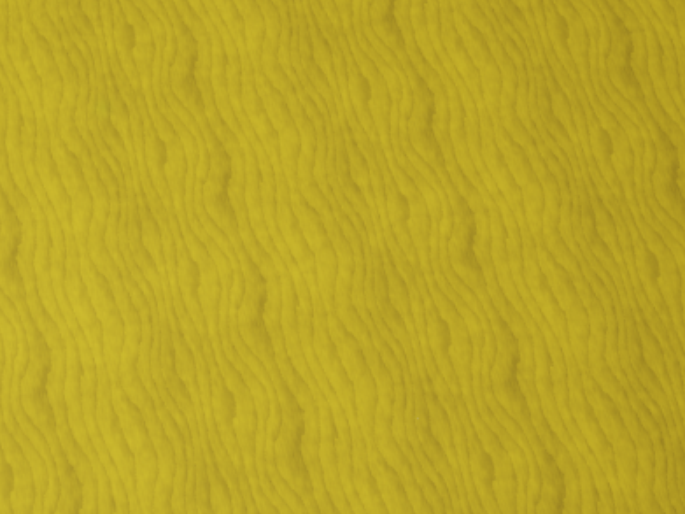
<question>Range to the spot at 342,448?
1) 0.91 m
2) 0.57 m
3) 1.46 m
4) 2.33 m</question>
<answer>3</answer>
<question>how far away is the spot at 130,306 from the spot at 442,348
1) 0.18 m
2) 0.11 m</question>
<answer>2</answer>
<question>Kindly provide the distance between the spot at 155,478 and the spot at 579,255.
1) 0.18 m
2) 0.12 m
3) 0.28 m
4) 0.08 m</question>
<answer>1</answer>
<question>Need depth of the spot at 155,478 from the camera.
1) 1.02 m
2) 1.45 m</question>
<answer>2</answer>
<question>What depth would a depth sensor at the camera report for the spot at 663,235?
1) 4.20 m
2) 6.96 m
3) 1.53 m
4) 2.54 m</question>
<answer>3</answer>
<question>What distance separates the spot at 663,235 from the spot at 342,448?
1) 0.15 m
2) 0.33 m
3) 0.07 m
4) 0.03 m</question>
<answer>1</answer>
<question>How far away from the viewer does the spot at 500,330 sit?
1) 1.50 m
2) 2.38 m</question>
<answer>1</answer>
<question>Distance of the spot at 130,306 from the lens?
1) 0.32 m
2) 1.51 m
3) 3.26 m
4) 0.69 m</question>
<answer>2</answer>
